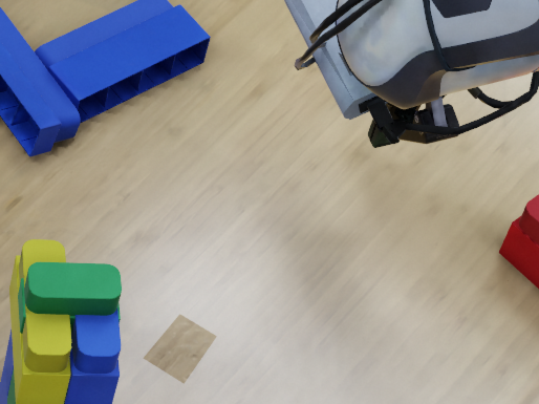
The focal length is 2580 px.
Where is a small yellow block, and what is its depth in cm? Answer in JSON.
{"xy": [39, 374], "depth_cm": 166.1}
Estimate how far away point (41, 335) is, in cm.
165.4
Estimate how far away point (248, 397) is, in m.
1.827
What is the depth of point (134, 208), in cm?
190.0
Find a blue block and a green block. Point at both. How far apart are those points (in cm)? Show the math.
Blue block: pixel (141, 52), depth ≈ 194.6 cm
Green block: pixel (63, 298), depth ≈ 165.2 cm
Offset in the image plane ≈ 18.6 cm
Depth offset = 194.6 - 165.2 = 29.4 cm
Total distance = √(offset in the image plane² + depth offset²) = √(18.6² + 29.4²) = 34.8 cm
